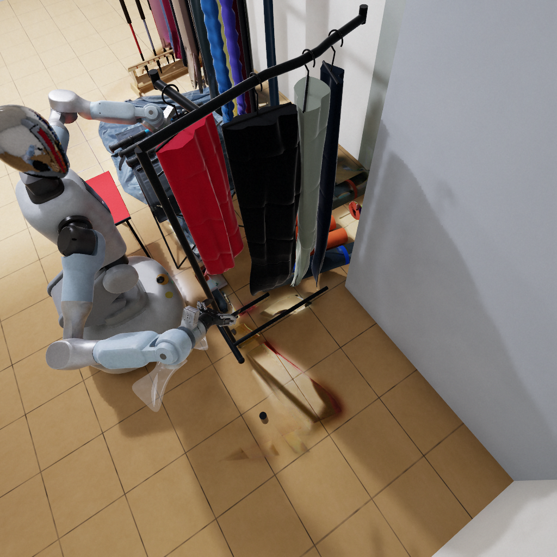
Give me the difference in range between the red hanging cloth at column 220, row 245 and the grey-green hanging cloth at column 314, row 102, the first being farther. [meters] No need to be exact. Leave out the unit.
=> 0.4
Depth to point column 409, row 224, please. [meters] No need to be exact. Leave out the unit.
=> 1.3
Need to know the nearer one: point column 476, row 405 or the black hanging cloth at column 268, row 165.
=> black hanging cloth at column 268, row 165
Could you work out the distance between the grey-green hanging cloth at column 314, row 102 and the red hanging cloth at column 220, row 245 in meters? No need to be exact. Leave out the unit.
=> 0.6
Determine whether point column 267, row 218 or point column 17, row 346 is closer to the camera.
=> point column 267, row 218
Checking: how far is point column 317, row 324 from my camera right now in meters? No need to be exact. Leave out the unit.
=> 2.0
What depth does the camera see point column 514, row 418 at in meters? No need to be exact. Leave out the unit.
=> 1.3
